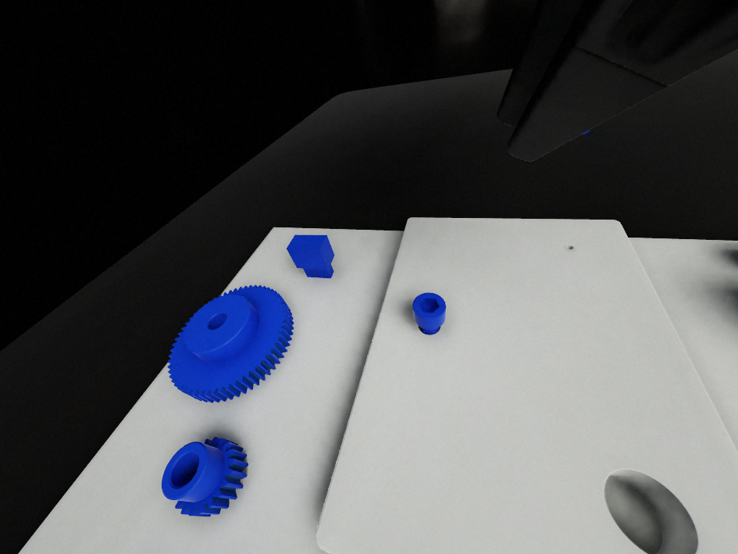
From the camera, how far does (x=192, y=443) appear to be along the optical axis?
0.305ft

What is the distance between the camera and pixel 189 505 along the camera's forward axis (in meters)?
0.09

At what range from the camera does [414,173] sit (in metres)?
0.24

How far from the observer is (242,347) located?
4.99 inches

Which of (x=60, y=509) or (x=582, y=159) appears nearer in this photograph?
(x=60, y=509)

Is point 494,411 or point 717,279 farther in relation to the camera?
point 717,279

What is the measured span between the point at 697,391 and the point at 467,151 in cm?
22.6

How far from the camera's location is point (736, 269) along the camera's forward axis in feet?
0.40

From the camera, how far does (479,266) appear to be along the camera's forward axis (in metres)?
0.13

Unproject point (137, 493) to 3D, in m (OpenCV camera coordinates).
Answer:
(-0.090, 0.084, 0.105)

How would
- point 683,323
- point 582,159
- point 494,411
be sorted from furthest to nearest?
1. point 582,159
2. point 683,323
3. point 494,411

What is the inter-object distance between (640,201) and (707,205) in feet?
0.09

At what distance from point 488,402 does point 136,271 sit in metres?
0.27

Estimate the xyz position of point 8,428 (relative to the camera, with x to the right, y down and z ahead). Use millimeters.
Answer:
(-194, 81, 142)

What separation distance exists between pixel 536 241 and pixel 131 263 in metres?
0.31

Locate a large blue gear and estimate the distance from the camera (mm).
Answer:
(240,344), 125 mm

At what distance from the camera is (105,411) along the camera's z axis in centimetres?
13.8

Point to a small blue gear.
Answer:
(209, 471)

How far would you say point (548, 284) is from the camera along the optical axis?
0.383ft
